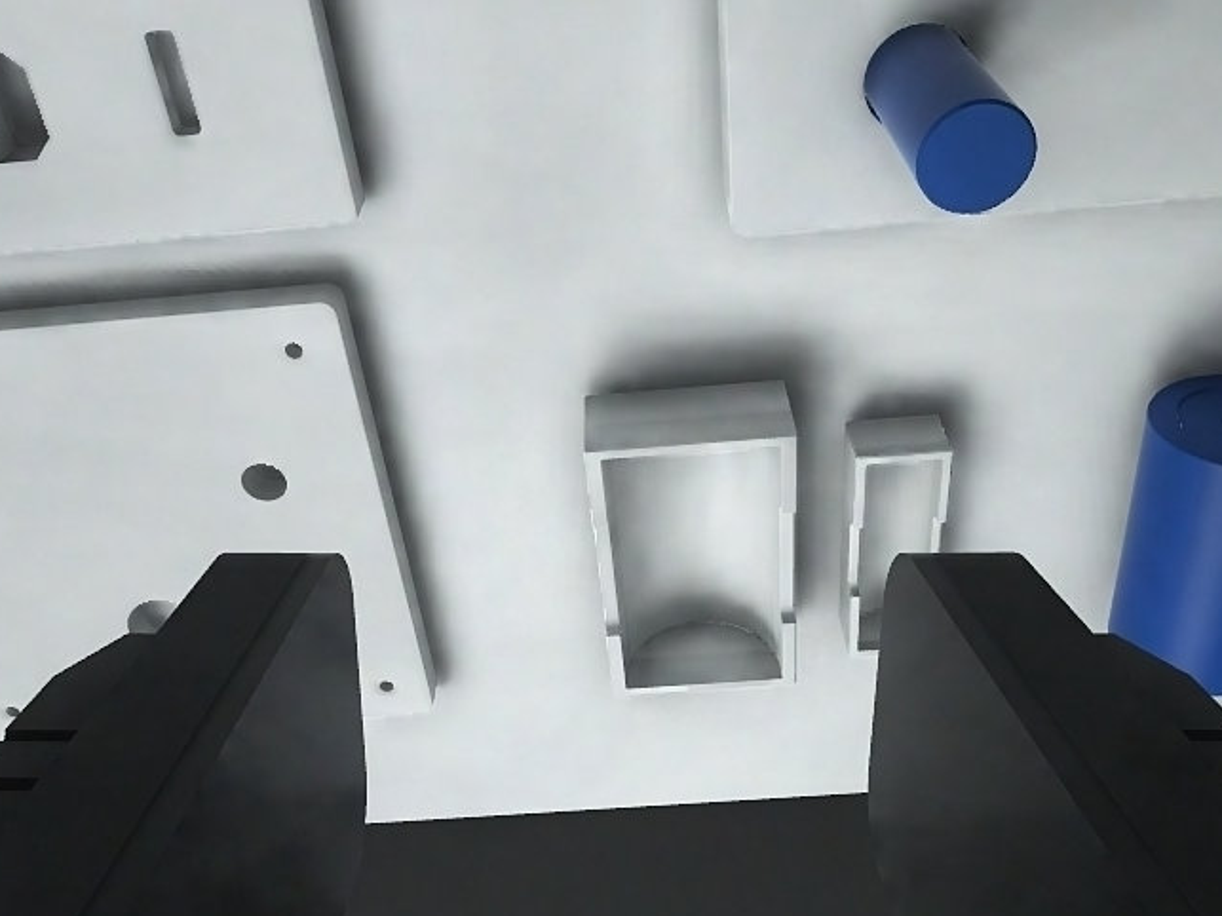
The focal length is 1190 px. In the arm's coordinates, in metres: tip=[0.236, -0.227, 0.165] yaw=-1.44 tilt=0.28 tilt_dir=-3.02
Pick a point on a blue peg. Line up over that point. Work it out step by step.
Blue peg: pixel (945, 130)
Spot straight below the gripper: (603, 23)
Error right in the image ≈ 0.046 m
Error up in the image ≈ -0.002 m
Image right, in the arm's axes = (cos(yaw), sin(yaw)) = (cos(-1.44), sin(-1.44)) = (0.130, -0.991)
Image up, in the arm's axes = (-sin(yaw), cos(yaw)) = (0.991, 0.130)
Move = error right × image right + error up × image up = 0.046 × (0.130, -0.991) + (-0.002) × (0.991, 0.130) = (0.004, -0.046) m
Target = tip + move = (0.236, -0.227) + (0.004, -0.046) = (0.240, -0.273) m
Length of the move = √(0.004² + (-0.046)²) = 0.046 m
Lined up before the move (within 0.02 m)? 0.046 ≥ 0.02, so no
